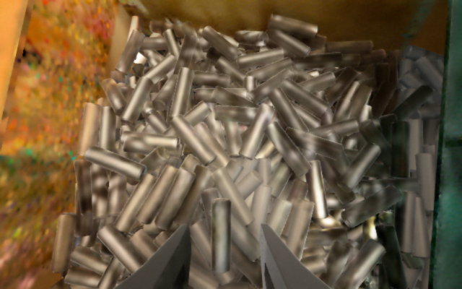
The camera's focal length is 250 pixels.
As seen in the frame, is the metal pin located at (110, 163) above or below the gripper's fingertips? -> above
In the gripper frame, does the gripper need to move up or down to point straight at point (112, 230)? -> down
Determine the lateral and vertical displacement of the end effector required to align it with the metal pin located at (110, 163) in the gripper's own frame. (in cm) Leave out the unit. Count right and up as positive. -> [-6.3, +1.2]
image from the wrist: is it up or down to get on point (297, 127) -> up
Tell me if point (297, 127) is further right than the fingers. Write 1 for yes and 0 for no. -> 1
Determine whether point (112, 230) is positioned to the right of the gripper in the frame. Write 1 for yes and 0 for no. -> 0
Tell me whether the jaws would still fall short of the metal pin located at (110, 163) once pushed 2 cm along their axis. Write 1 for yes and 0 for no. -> 1
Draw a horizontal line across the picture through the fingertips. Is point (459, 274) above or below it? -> below
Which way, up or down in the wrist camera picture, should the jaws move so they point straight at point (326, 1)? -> up
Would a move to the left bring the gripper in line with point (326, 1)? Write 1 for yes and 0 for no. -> 0
